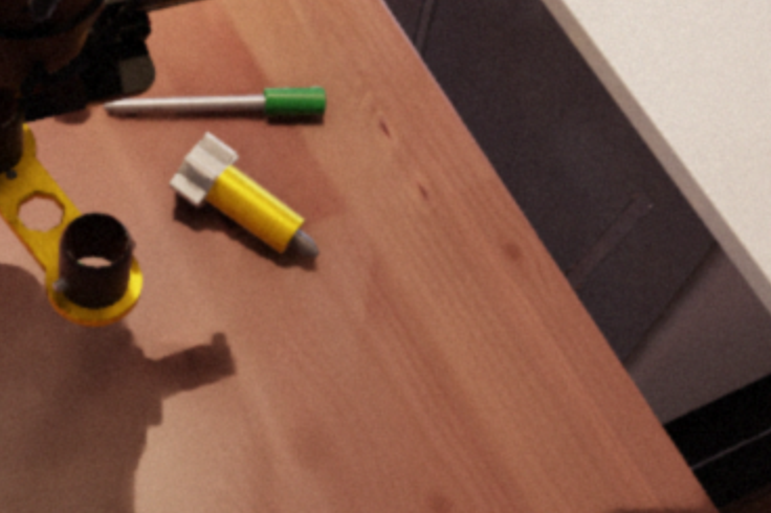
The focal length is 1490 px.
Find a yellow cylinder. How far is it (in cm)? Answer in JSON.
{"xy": [262, 208], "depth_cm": 68.5}
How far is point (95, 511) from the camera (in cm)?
62.7
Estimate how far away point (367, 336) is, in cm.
68.5
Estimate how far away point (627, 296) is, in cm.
109.5
